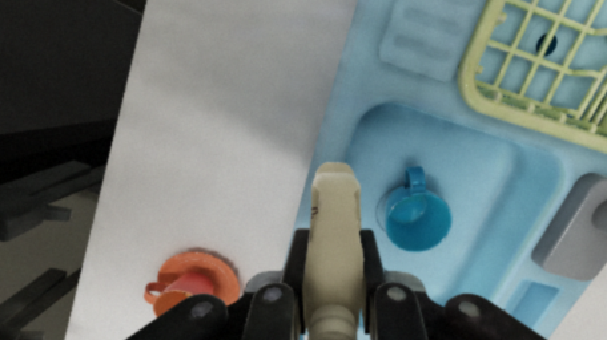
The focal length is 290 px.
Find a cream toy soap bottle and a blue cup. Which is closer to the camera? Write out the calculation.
Cream toy soap bottle: at (344, 256), depth ≈ 9.4 cm
Blue cup: at (410, 222), depth ≈ 29.4 cm
Depths: 9.4 < 29.4
Closer: cream toy soap bottle
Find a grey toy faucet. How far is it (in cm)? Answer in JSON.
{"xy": [571, 247], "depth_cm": 22.2}
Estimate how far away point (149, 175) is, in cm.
31.0
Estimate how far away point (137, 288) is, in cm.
36.2
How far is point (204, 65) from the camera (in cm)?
27.3
